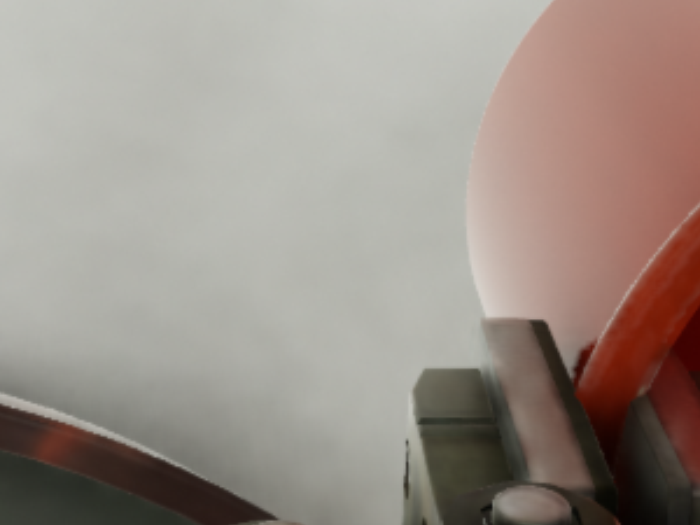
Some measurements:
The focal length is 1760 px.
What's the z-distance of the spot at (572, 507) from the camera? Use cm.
About 12.5 cm
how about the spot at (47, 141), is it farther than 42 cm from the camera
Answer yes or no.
No
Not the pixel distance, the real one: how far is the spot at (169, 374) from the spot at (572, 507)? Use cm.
About 20.6 cm
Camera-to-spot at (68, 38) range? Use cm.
About 29.6 cm
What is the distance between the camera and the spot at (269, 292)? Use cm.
About 32.0 cm
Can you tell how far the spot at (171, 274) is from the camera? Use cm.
About 31.6 cm
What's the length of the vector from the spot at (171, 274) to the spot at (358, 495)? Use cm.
About 5.9 cm
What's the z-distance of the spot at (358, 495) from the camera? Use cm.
About 34.0 cm
